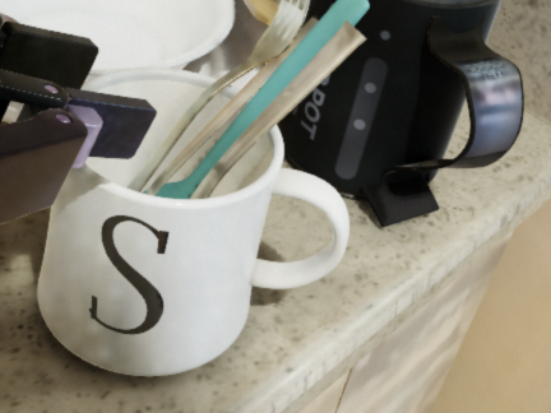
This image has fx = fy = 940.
line length point (x=375, y=249) to the metal utensil at (x=272, y=47) = 14.6cm
the fork at (x=279, y=106) / point (x=380, y=114) distance = 12.0cm
depth of the fork at (x=279, y=106) = 38.8cm
camera distance point (x=375, y=249) minus point (x=168, y=98) = 8.2cm
